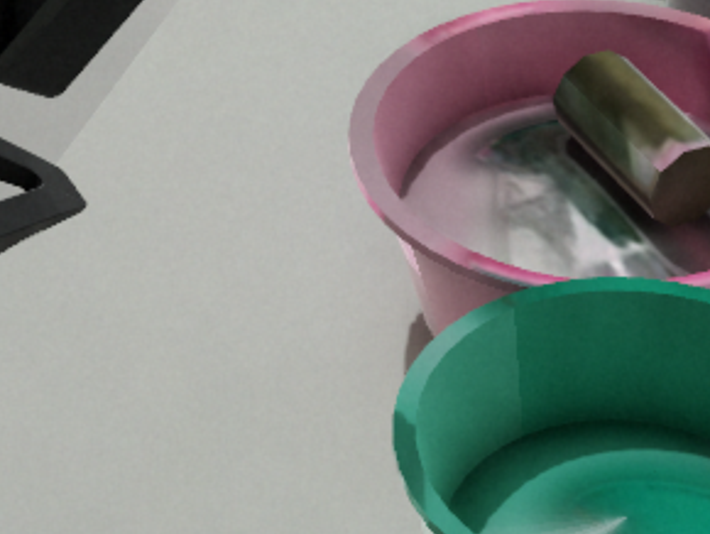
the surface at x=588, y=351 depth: 70.5 centimetres
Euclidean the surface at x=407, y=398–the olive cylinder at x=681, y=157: 14.7 centimetres
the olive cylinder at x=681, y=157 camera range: 75.8 centimetres
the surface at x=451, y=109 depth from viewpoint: 82.6 centimetres
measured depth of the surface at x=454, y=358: 67.9 centimetres
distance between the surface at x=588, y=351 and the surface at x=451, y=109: 14.7 centimetres
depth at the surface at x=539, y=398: 70.7 centimetres
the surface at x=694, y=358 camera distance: 70.1 centimetres
